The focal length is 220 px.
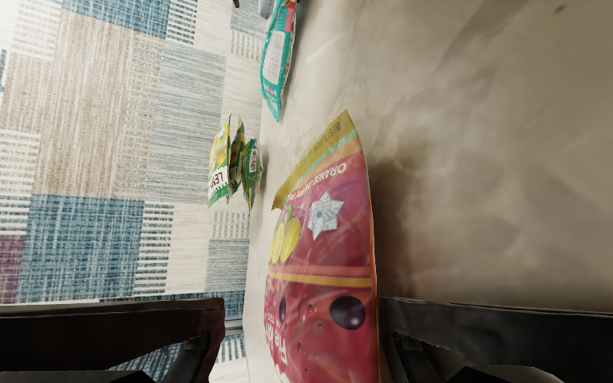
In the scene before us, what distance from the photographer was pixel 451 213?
68 mm

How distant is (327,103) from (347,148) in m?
0.088

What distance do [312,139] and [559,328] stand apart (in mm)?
177

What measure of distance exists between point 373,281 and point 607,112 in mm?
68

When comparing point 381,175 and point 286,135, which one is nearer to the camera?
point 381,175

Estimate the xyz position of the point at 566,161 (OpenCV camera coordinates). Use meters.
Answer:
(0.053, -0.006, 0.046)

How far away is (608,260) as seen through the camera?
4.0 centimetres

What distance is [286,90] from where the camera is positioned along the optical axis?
12.32 inches

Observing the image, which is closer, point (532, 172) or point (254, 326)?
point (532, 172)

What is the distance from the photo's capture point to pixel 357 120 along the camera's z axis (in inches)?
4.88

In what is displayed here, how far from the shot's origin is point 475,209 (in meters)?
0.061

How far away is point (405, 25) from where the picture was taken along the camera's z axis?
95mm

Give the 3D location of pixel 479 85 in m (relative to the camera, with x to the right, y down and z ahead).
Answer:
(0.049, -0.030, 0.064)

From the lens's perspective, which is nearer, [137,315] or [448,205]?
[137,315]

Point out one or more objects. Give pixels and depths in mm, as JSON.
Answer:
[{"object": "green snack bag", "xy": [219, 163], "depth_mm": 371}]

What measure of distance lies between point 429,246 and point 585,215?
3.6 centimetres

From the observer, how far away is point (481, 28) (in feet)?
0.212

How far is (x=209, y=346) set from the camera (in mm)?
70
